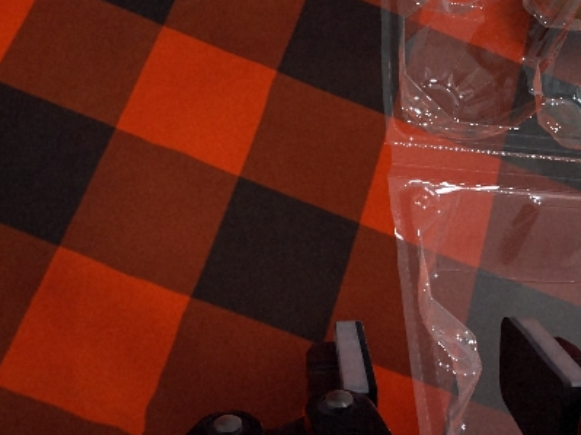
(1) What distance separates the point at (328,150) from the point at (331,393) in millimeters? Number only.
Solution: 113
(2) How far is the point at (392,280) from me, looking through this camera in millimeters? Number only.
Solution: 210
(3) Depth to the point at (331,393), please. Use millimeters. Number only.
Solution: 121
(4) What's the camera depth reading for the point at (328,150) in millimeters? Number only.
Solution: 221
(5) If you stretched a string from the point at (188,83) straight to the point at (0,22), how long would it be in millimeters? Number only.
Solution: 62
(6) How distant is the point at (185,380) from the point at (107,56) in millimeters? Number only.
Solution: 105
